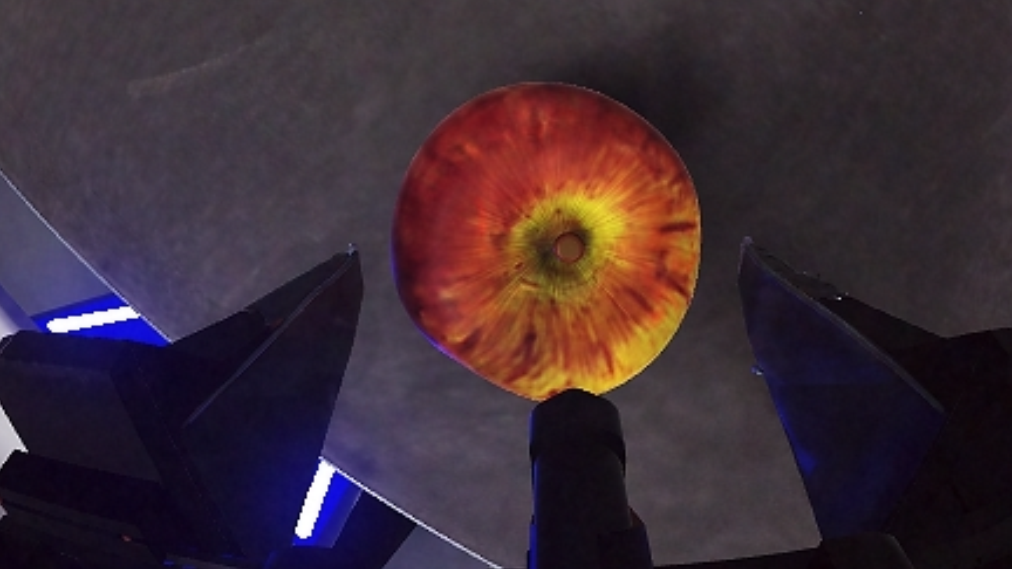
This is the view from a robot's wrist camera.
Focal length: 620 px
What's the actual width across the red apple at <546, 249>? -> 6 cm
